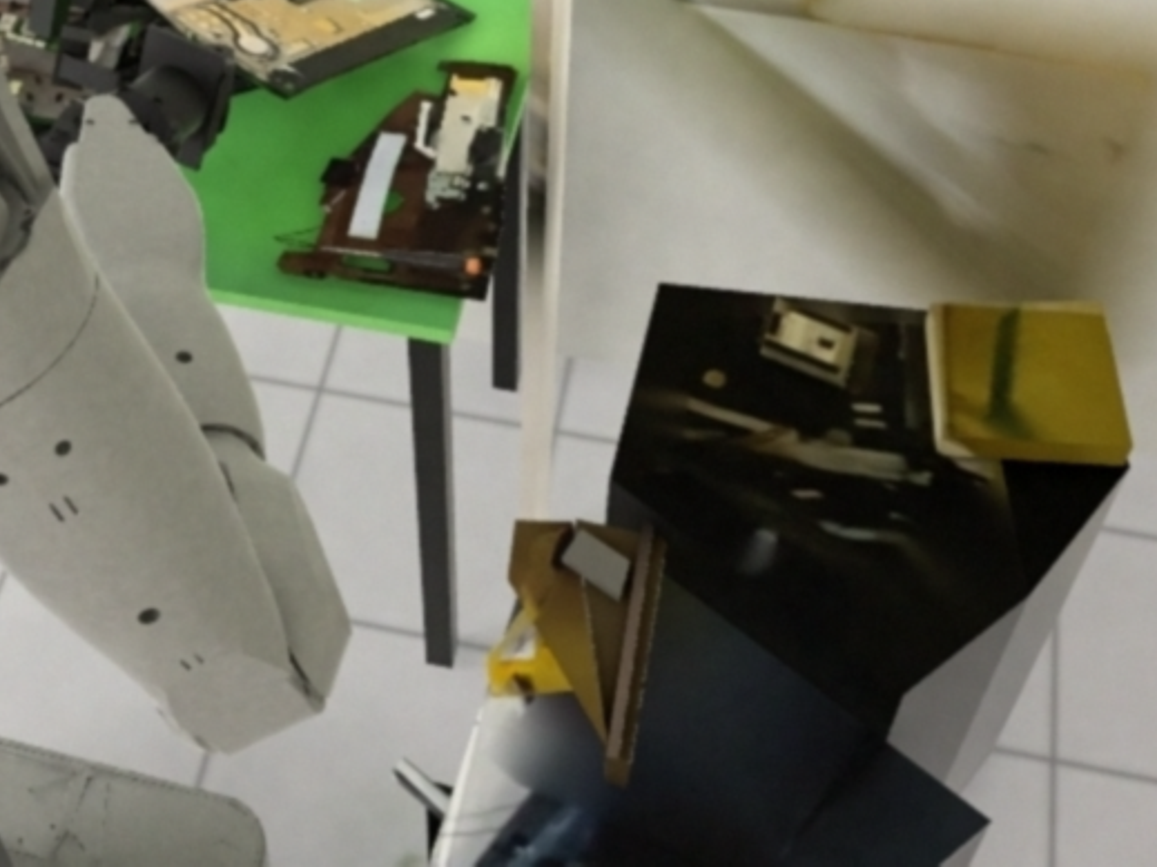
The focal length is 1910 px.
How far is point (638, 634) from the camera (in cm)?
152.8
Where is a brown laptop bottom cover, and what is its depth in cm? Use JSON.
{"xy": [431, 174], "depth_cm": 159.4}
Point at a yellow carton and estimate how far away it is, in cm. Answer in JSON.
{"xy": [1042, 402], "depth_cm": 159.5}
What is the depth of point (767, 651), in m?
1.571
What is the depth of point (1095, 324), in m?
1.645
